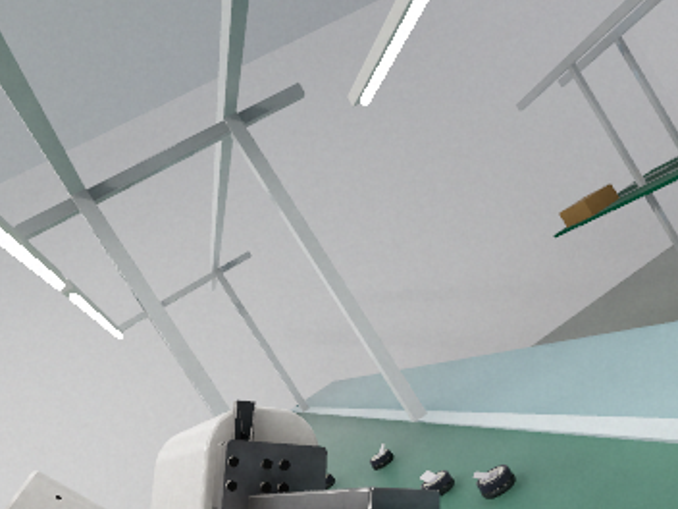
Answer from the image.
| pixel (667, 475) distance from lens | 68.5 centimeters |
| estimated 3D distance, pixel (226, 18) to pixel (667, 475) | 109.1 centimeters |
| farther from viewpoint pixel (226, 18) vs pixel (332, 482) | pixel (332, 482) |
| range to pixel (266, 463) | 23.1 centimeters |
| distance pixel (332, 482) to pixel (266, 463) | 143.7 centimeters |
